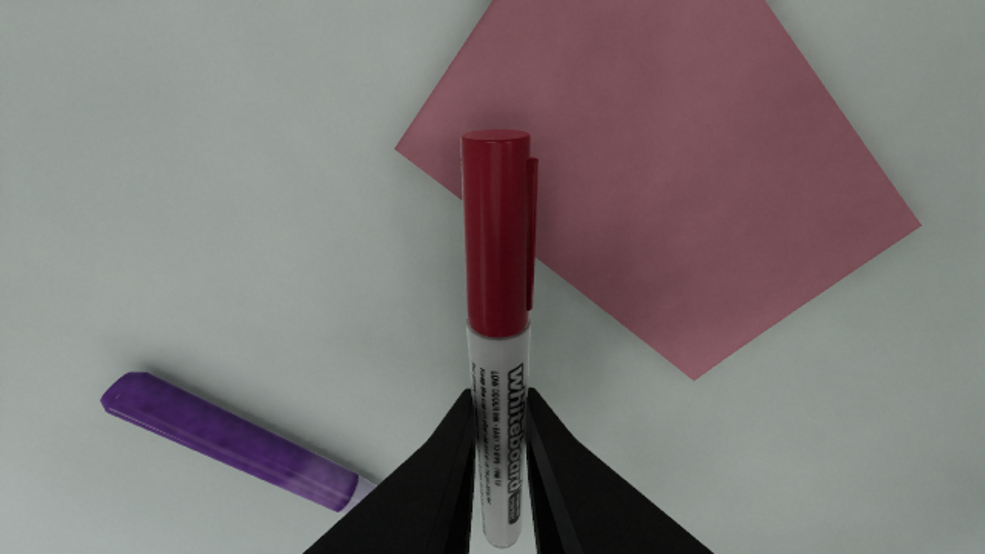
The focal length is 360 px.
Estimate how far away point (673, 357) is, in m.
0.122
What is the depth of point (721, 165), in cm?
9.2
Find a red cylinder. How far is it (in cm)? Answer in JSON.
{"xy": [494, 226], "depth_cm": 7.1}
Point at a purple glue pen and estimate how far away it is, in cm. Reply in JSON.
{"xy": [297, 463], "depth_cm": 14.0}
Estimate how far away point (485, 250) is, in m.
0.074
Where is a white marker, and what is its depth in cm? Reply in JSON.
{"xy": [504, 473], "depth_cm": 11.1}
